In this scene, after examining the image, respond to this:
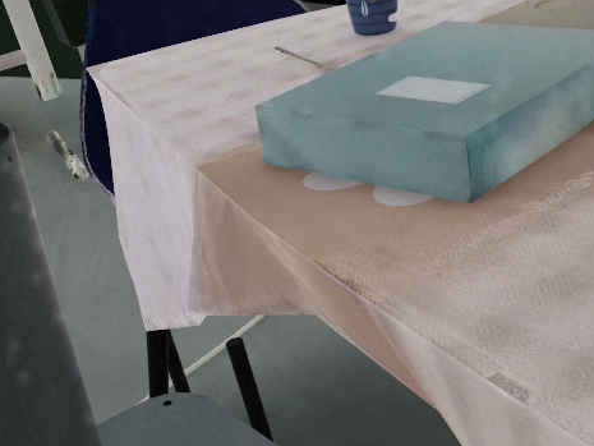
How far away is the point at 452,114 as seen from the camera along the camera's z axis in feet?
2.590

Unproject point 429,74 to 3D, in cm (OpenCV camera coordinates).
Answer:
(12.7, -14.2, 90.2)

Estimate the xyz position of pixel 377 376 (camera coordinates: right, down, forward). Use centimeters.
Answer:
(16.2, 30.8, 192.3)

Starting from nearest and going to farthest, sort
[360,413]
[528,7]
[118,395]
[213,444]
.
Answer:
1. [528,7]
2. [213,444]
3. [360,413]
4. [118,395]

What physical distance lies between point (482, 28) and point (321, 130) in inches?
11.70

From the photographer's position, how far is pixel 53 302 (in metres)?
0.868

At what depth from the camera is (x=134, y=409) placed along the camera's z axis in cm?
131.8

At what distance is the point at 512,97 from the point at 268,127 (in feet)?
0.740

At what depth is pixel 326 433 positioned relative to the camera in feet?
5.835

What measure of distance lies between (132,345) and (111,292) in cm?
29.2

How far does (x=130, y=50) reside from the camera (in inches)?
66.42

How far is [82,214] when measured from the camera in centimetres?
293.4

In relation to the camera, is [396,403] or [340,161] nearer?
[340,161]

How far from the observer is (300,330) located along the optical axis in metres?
2.128

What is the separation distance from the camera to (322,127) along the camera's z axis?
0.838 m

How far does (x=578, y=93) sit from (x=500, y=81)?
0.074 meters

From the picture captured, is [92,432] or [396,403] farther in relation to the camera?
[396,403]

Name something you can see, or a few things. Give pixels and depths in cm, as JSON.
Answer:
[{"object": "flat light blue box", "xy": [495, 95], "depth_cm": 82.0}]
